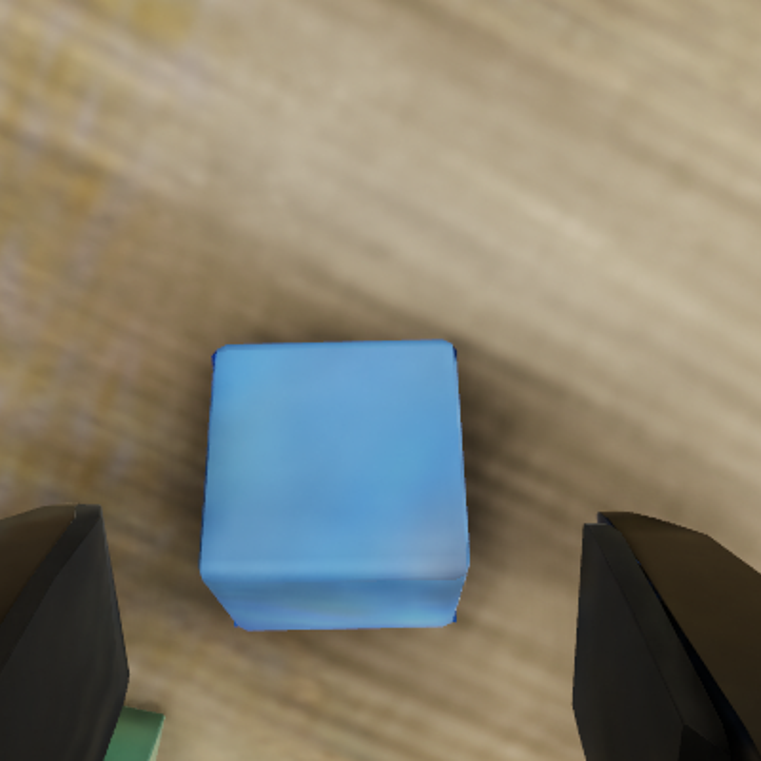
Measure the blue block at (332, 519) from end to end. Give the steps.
Real size ≈ 3.8 cm
Opposite edges: (329, 342), (335, 629)
Size in pixels = √((335 - 329)² + (629 - 342)²) = 287 px
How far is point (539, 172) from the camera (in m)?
0.10
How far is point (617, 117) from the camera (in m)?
0.10
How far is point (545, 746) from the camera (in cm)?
12.8
